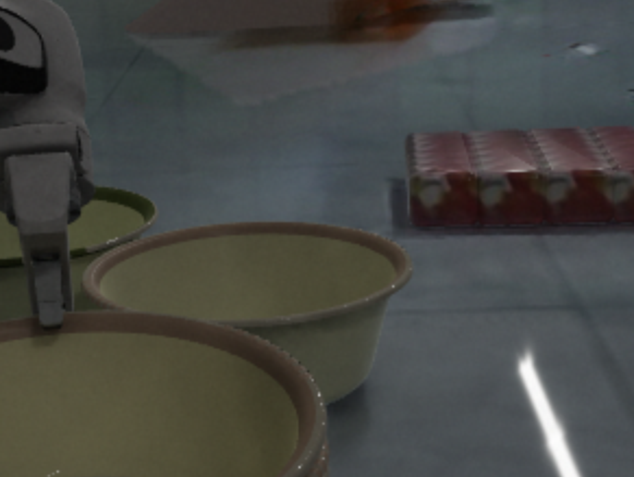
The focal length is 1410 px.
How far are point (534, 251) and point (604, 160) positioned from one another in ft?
0.770

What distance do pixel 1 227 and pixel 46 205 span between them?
892 mm

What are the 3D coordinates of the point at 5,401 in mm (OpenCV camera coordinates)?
(-243, 128, 1093)

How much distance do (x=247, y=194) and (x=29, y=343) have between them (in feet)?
4.256

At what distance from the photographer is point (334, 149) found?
8.817 feet

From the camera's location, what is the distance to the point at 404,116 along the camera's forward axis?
116.34 inches

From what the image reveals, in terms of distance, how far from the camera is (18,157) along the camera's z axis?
3.470ft

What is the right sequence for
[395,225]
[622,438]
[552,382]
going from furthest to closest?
[395,225]
[552,382]
[622,438]

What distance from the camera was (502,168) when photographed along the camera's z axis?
2.125m

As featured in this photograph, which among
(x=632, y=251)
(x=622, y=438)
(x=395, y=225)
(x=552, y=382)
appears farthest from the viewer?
(x=395, y=225)

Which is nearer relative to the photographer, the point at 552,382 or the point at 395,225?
the point at 552,382

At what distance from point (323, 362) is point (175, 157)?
1.284 meters

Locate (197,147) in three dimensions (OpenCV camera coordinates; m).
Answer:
(-0.234, -0.179, 2.756)

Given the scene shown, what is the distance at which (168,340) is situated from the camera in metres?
1.093

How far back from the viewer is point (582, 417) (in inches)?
57.85

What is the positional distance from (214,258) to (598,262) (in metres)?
0.563

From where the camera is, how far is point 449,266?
1961 mm

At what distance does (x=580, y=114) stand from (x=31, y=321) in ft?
6.481

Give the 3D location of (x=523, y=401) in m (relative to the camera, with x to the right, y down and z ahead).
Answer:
(0.213, 0.169, 1.510)

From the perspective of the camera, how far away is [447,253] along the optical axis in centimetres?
201.9

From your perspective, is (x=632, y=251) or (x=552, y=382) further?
(x=632, y=251)

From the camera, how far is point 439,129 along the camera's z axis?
281.7 centimetres
